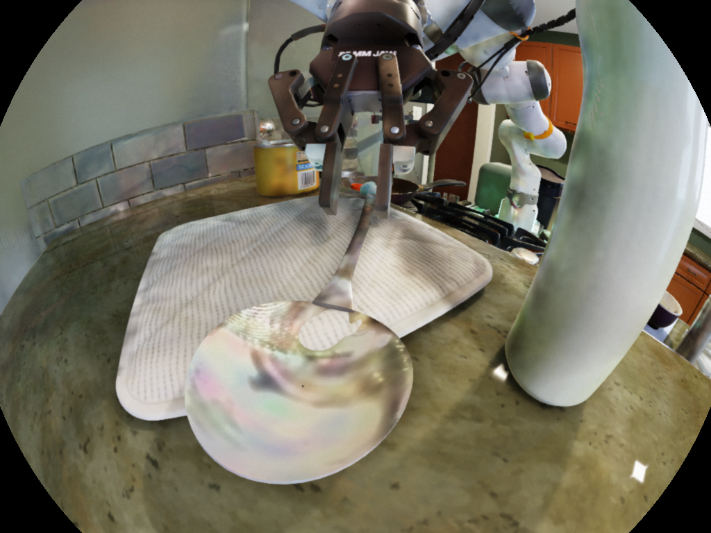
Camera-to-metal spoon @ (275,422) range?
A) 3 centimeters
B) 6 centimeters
B
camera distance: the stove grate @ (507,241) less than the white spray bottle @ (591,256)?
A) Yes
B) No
B
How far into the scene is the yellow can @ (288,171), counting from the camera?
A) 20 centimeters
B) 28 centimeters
B
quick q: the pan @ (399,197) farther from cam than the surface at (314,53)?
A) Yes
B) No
B
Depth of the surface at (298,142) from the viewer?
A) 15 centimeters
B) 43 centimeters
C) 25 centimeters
A
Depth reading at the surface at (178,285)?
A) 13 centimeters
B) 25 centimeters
A
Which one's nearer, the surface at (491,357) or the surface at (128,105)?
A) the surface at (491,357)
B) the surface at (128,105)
A
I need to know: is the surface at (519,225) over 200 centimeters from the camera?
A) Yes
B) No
B
